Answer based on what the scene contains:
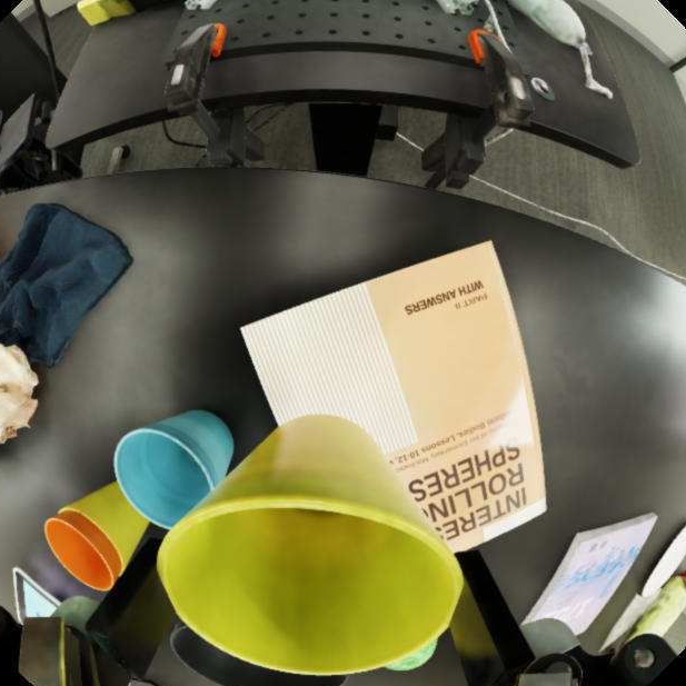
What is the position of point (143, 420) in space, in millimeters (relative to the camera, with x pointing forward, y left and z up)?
(251, 184, -73)

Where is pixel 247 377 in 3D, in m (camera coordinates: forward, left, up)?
(0.250, 0.077, -0.028)

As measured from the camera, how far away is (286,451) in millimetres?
82

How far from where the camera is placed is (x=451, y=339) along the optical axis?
0.690ft

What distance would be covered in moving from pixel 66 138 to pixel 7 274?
0.478 ft

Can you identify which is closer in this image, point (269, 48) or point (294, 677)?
point (269, 48)

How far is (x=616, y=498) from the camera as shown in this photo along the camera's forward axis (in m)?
0.281

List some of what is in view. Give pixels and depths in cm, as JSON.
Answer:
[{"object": "dark blue cloth", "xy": [76, 275], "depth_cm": 21.7}, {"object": "white blue book", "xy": [569, 587], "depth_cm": 27.6}, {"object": "yellow cup", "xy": [266, 576], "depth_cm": 9.6}]

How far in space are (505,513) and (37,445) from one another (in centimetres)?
51.6

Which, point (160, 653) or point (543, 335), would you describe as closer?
point (543, 335)

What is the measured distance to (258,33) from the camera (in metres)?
0.159

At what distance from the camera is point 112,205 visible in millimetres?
231

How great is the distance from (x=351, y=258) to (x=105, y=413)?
0.277 metres

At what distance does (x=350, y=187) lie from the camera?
0.784 ft

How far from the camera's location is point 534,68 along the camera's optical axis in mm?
174

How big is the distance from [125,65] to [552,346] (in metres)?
0.486

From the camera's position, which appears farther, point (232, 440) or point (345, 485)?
point (232, 440)

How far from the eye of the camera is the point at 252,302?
24.5 cm
